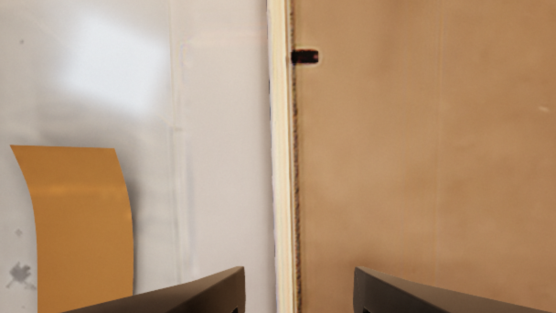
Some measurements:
How far must the arm move sideways so the gripper is aligned with the orange-brown paper strip at [91, 255] (centimetres)? Return JSON. Count right as positive. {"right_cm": -9.5}
I need to point straight at the spot at [529, 115]. How much left/right, how much up/down (centimetres)? Return JSON. Positive means right and down. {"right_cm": 8.4, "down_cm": -5.3}
What movement along the gripper's own three axes takes its tips to the spot at [383, 88] (centimetres)? Return JSON. Use signs: + is right and down and forward. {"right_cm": 3.2, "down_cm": -6.2, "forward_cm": 3.3}
How far must the end effector move forward until its tips are level with the orange-brown paper strip at [91, 255] (centimetres)? Return JSON. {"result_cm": 4.6}
Estimate how far the spot at [552, 40] sits to the left or right of the gripper tips. Measure in centimetres. Return JSON. Use signs: + is right. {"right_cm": 8.9}
The spot at [529, 115] — how far ahead of the fingertips along the approach axis (centimetres)? Return JSON. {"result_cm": 2.6}
Determine the axial distance between the fingertips and the spot at [552, 40]. Measure in centimetres. Return JSON. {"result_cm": 2.9}
